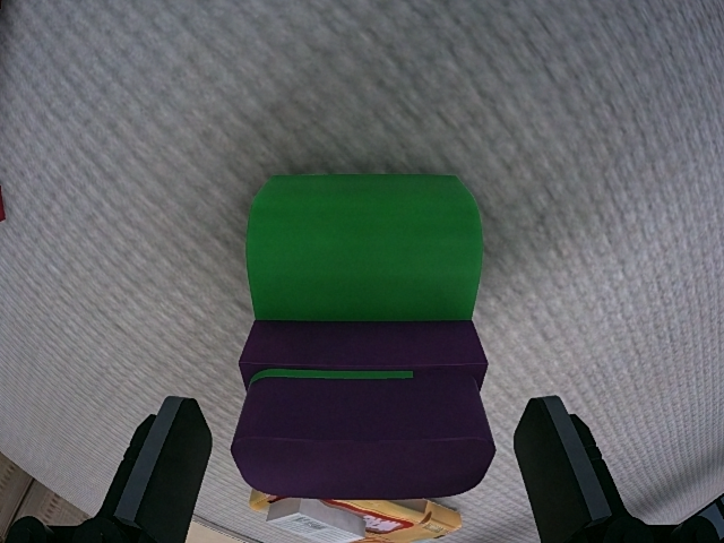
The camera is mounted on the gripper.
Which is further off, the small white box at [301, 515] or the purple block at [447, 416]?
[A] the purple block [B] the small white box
[B]
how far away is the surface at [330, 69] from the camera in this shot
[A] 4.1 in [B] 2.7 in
[A]
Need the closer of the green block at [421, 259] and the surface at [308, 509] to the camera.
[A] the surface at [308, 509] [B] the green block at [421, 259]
[B]
